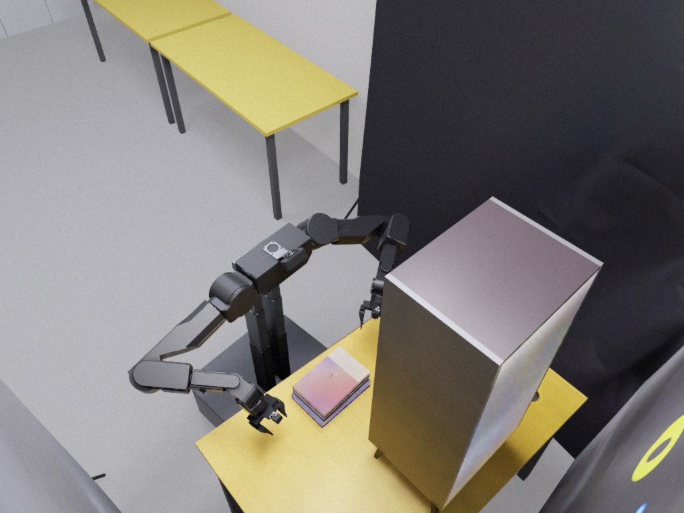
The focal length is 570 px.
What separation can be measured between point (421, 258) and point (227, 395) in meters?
1.667

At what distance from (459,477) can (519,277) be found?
0.653m

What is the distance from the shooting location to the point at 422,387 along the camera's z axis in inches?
55.11

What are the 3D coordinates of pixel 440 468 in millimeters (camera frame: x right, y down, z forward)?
(272, 585, 1564)

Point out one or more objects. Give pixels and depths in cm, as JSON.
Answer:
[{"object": "cabinet", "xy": [431, 418], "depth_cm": 144.9}, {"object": "blue violet book", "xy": [299, 402], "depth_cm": 206.6}]

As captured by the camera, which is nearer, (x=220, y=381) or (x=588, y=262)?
(x=588, y=262)

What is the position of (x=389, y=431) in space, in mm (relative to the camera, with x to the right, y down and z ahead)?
(143, 526, 1702)

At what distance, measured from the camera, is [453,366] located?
1.241 m

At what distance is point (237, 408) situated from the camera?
8.591 ft

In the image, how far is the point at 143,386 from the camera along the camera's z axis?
1.698 meters

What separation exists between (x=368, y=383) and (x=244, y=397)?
52.9 cm

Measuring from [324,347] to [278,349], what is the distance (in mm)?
379

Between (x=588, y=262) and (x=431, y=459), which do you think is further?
(x=431, y=459)

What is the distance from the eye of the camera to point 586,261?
130.4 cm

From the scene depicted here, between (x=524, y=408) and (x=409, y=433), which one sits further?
(x=524, y=408)

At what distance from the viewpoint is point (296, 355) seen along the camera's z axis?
9.236 ft

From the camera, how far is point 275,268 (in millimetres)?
1917

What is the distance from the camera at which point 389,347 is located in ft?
4.664
